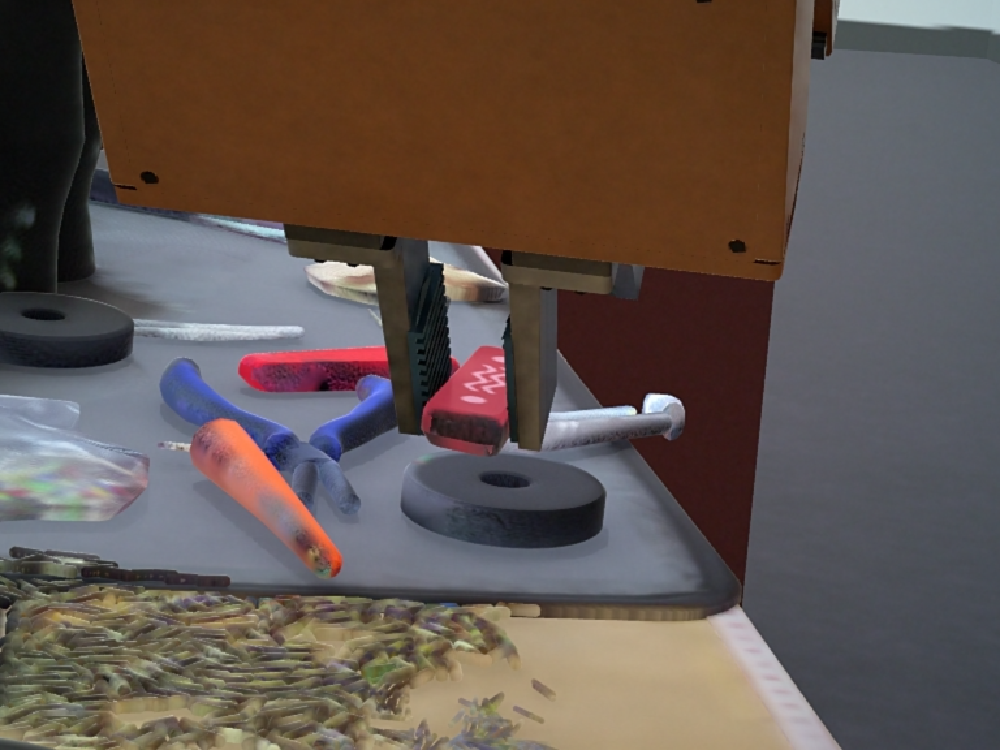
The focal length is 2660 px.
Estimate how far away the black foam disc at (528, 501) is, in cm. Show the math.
Actual size ≈ 6.2 cm
Edge pixels: (402, 487), (604, 510)
Apparent size = √((604 - 402)² + (510 - 487)²) = 203 px
Depth = focal length · actual size / apparent size = 2660 · 6.2 / 203 = 81.2 cm
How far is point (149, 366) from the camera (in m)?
0.949
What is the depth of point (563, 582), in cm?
77.7
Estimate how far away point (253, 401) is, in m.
0.922
